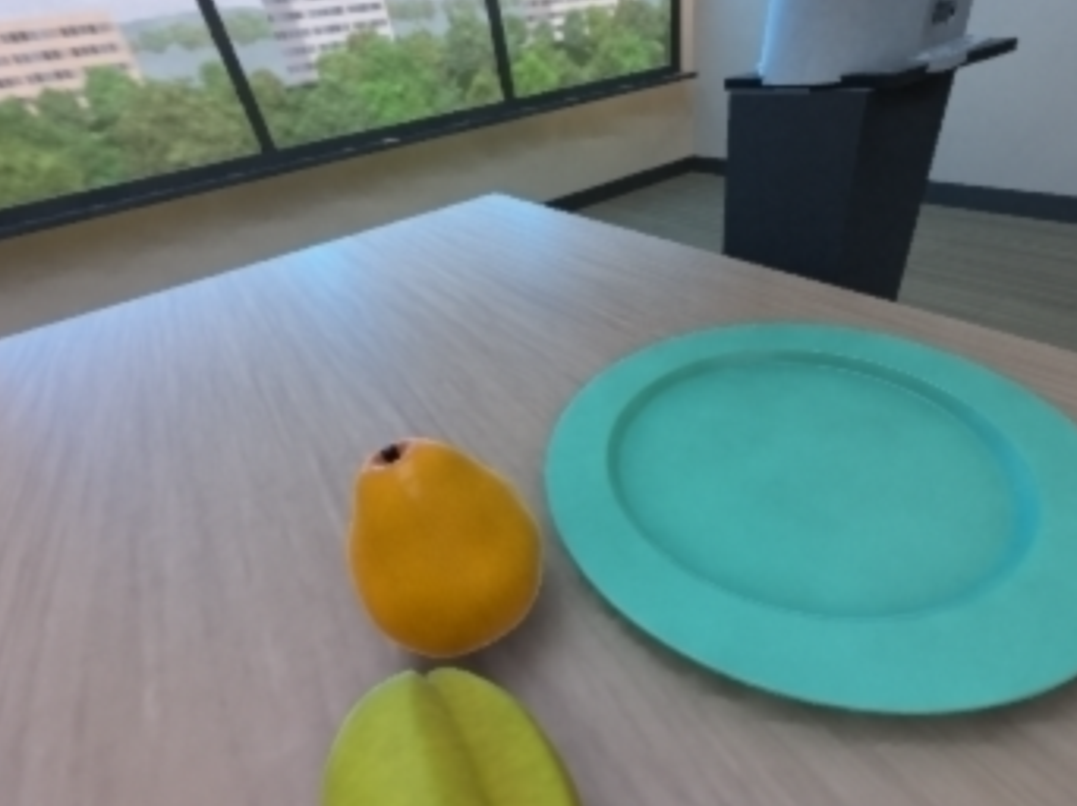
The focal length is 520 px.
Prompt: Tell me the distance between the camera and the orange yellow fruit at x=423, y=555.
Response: The camera is 17 centimetres from the orange yellow fruit at x=423, y=555.

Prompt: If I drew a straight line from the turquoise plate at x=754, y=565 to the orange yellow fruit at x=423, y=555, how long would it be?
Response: Around 13 centimetres.

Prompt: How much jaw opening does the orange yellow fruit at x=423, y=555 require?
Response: 7 centimetres, roughly.

